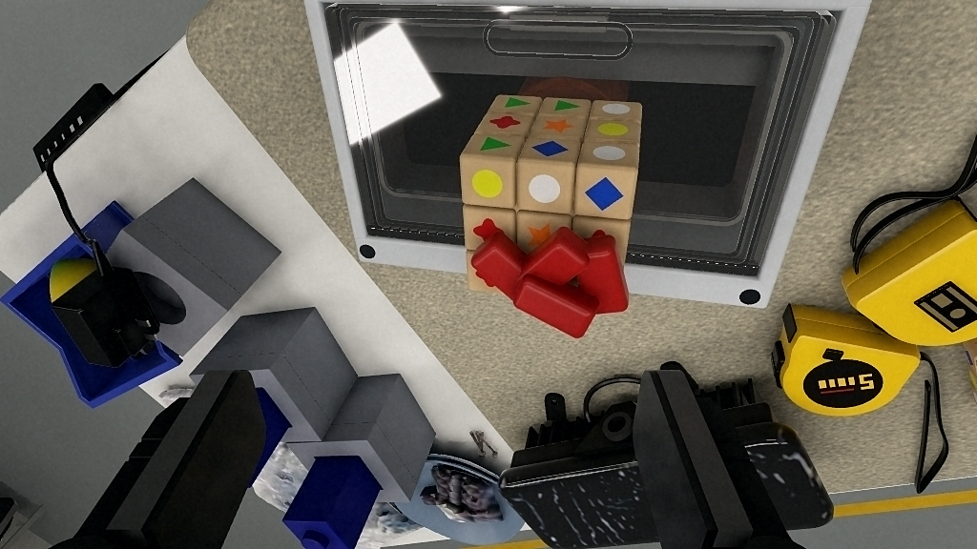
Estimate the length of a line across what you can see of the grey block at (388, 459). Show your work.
True span ~ 10.6 cm
Endpoints: (340, 407), (415, 488)
Apparent span = sqrt((415 - 340)**2 + (488 - 407)**2) = 110 px
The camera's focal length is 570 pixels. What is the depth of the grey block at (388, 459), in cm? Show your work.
Distance = focal length * true span / apparent span = 570 * 10.6 / 110 = 54.9 cm
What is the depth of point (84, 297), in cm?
39.7
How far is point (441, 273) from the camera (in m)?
0.402
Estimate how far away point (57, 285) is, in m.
0.481
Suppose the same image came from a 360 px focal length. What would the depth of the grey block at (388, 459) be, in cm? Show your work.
Distance = focal length * true span / apparent span = 360 * 10.6 / 110 = 34.7 cm
